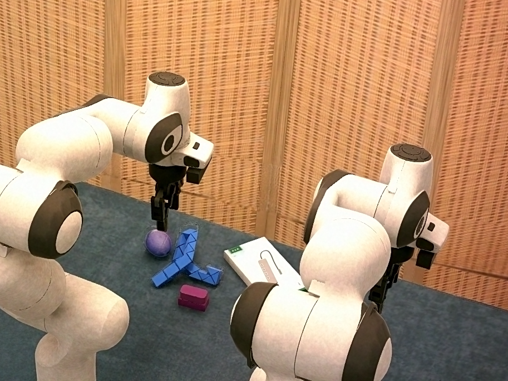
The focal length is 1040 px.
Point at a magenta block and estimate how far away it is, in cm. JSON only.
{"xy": [192, 296], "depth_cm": 231.6}
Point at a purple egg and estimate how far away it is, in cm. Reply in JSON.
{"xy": [158, 248], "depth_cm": 244.2}
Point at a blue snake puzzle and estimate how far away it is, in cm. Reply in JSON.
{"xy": [180, 255], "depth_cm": 244.8}
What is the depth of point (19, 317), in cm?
175.9
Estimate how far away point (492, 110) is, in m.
2.787
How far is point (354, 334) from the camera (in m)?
1.340
